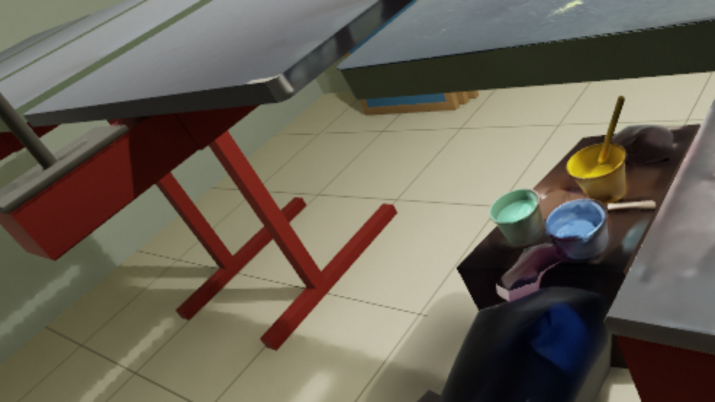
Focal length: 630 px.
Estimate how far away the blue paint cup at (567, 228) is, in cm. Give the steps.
True size ≈ 10.2 cm
Edge pixels: (545, 228), (607, 228)
Size in the image = 607 - 545 = 62 px
Depth = focal length × true size / size in the image = 630 × 10.2 / 62 = 103.6 cm
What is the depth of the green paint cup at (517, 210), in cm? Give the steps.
True size ≈ 10.7 cm
Edge pixels: (504, 194), (539, 237)
Size in the image = √((539 - 504)² + (237 - 194)²) = 55 px
Depth = focal length × true size / size in the image = 630 × 10.7 / 55 = 122.6 cm
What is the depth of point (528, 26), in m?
0.232
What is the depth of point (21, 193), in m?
0.393
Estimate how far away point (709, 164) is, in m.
0.150
